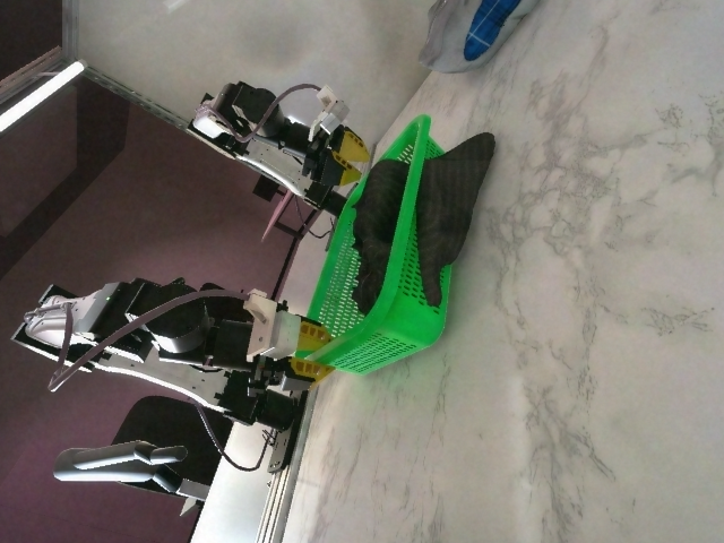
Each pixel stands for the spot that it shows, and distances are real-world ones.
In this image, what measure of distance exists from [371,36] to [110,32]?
2.580ft

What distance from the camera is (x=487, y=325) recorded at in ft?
1.340

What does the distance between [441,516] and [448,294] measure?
239 millimetres

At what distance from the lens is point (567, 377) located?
0.985ft

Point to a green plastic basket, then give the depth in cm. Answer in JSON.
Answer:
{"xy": [385, 341], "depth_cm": 47.1}

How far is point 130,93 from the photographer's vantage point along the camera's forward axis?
1.325m

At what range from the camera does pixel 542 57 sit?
0.565m

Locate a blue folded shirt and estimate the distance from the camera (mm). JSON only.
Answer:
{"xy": [476, 41], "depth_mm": 712}

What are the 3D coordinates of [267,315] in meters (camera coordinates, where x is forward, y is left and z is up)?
(0.425, 0.098, -0.045)

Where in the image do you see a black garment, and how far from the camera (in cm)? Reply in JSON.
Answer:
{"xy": [441, 223], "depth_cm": 49.5}

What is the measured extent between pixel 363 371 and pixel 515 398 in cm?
27.4

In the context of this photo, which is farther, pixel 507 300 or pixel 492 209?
pixel 492 209

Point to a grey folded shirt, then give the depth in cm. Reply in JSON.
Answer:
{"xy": [447, 25], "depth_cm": 70.7}

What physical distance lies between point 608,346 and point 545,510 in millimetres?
117

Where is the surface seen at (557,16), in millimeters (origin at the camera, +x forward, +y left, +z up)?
(582, -279, 364)

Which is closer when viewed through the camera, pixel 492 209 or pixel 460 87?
pixel 492 209

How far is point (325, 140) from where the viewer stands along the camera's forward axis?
69.0 centimetres

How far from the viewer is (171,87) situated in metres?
1.320

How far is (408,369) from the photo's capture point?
0.502 metres

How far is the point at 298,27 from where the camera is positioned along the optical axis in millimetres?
1127

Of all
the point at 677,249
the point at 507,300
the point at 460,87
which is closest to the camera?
the point at 677,249
